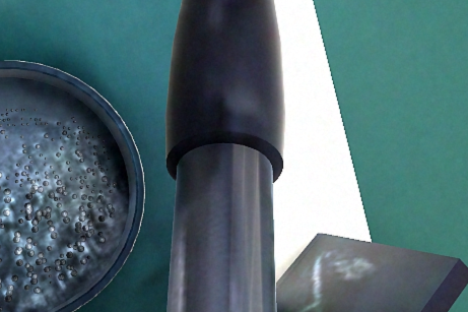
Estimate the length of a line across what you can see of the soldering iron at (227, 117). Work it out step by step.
Physical span ≈ 2.1 cm
Edge pixels: (165, 116), (286, 118)
Span in pixels = √((286 - 165)² + (118 - 116)²) = 121 px
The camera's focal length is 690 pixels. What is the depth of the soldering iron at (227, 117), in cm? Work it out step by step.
Depth = focal length × physical span / span in pixels = 690 × 2.1 / 121 = 12.0 cm
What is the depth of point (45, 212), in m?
0.22
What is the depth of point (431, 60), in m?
0.29
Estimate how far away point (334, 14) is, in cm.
27.6
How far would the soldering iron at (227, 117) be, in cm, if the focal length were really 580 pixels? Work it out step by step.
Depth = focal length × physical span / span in pixels = 580 × 2.1 / 121 = 10.1 cm
